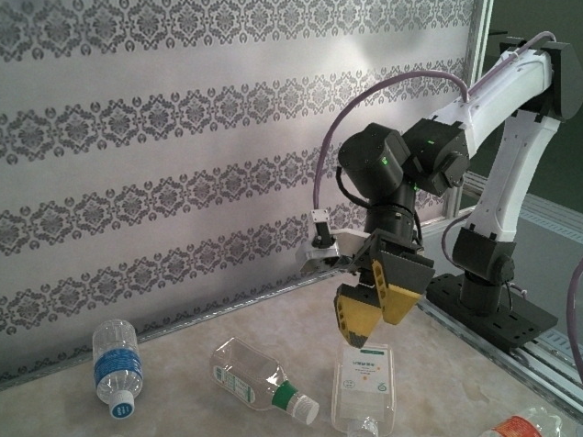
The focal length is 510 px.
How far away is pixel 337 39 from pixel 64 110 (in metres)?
0.468

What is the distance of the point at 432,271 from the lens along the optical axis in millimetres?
504

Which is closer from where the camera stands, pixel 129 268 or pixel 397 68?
pixel 129 268

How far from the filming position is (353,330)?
578mm

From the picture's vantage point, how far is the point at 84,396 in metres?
0.711

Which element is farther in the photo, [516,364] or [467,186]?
[467,186]

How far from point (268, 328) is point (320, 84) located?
1.441ft

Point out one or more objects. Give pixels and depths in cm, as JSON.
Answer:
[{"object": "large clear plastic bottle", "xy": [355, 391], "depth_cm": 65.1}]

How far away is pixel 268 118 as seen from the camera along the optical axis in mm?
878

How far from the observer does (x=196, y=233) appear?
0.889 m

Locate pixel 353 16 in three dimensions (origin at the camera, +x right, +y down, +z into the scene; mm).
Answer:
(108, -355, 887)

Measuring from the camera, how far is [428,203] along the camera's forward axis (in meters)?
1.193

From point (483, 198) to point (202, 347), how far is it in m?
0.499

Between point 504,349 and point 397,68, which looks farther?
point 397,68

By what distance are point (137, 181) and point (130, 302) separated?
22.0cm

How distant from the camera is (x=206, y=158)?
0.844 metres

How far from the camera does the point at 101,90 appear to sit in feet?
2.346

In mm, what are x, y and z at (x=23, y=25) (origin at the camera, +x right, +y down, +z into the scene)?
(-337, -243, 635)
